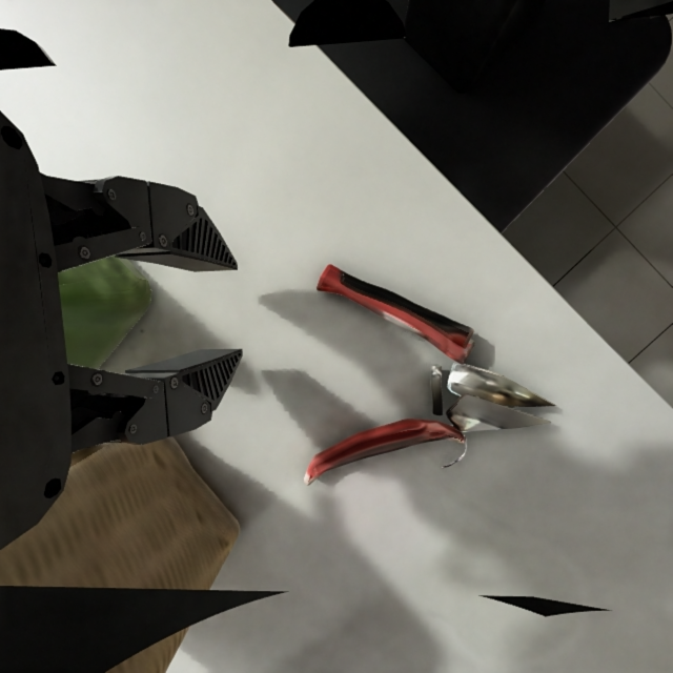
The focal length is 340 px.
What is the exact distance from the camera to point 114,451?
0.196 metres

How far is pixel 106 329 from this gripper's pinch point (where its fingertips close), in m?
0.079

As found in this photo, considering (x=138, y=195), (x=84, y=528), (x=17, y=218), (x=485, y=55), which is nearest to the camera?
(x=17, y=218)

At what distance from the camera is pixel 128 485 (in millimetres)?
188

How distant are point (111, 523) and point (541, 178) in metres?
0.726

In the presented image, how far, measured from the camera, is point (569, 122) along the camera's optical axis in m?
0.578

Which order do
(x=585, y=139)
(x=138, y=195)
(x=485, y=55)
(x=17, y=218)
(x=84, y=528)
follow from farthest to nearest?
1. (x=585, y=139)
2. (x=485, y=55)
3. (x=84, y=528)
4. (x=138, y=195)
5. (x=17, y=218)

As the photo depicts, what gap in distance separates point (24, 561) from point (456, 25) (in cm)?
69.1

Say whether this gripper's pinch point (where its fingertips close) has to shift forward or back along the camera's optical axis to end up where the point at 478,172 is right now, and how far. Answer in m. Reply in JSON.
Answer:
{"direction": "forward", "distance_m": 0.387}

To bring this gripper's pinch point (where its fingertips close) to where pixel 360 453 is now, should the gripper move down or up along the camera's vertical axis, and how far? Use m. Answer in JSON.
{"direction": "down", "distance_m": 0.092}

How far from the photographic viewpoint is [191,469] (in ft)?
0.786

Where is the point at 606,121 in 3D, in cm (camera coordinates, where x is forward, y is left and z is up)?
(57.8, -45.8, 36.5)

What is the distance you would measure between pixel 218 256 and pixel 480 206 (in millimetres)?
558

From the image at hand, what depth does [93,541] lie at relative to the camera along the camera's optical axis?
0.153m

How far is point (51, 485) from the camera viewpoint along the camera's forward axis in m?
0.072

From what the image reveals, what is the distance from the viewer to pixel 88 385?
0.095 m

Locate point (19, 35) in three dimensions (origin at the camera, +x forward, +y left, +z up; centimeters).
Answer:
(1.7, 1.6, 1.5)

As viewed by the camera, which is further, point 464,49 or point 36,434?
point 464,49

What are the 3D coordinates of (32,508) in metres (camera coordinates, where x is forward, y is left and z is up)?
(0.065, 0.059, -0.033)

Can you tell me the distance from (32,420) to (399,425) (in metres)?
0.188

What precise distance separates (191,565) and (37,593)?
21.5cm

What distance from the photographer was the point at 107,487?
177 millimetres

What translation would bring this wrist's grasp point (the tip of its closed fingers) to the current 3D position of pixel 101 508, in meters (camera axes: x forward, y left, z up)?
(-0.039, 0.044, -0.100)

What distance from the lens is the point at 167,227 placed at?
13.5cm

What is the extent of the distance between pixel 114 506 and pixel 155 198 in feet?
0.498

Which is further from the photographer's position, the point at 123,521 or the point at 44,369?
the point at 123,521

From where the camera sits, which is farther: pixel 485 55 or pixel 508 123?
pixel 508 123
